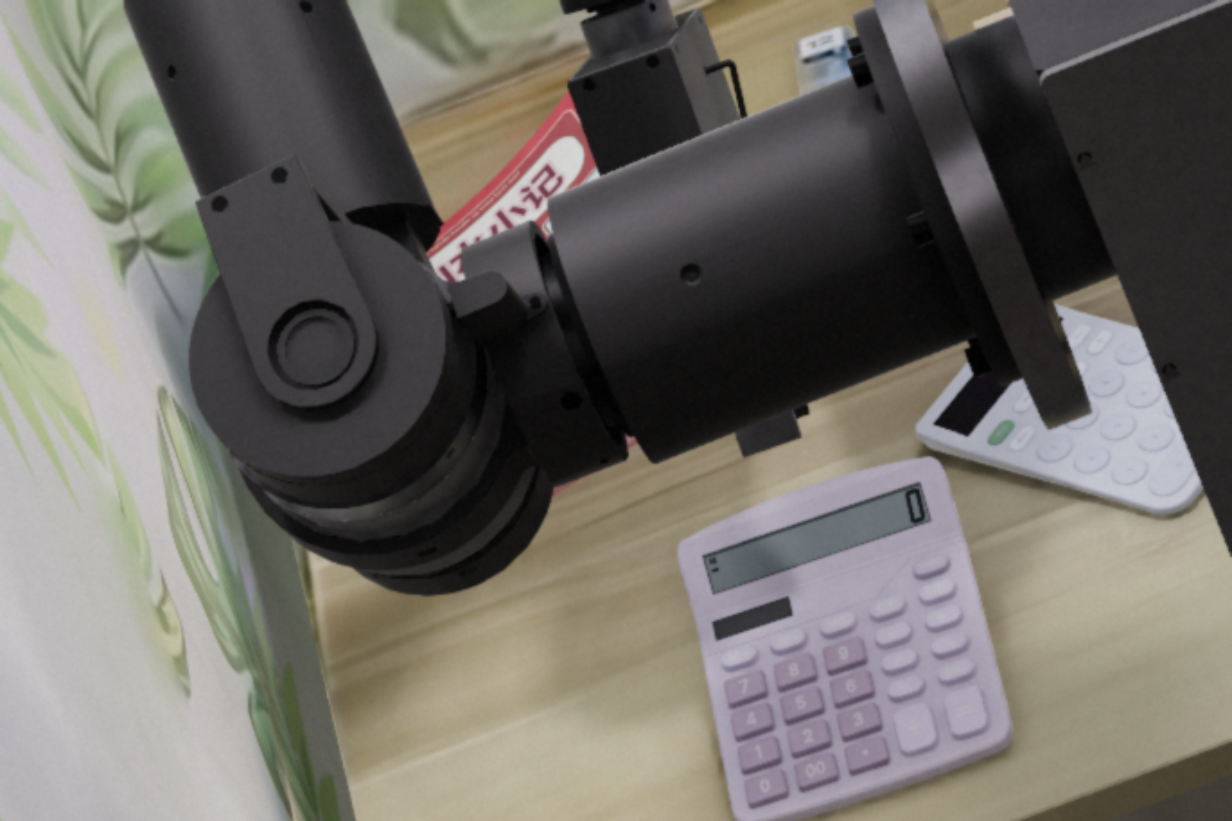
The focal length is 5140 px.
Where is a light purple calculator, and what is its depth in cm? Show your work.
Position in the image: (857, 572)
Edges: (706, 676), (982, 607)
Size in the image = sqrt((982 - 706)^2 + (676 - 607)^2) = 284 px
Real size: about 11.8 cm
Depth = focal length * real size / size in the image = 5140 * 11.8 / 284 = 213.6 cm
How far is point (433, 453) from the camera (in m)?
1.616
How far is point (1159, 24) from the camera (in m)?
1.518
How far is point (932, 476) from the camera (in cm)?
212.3
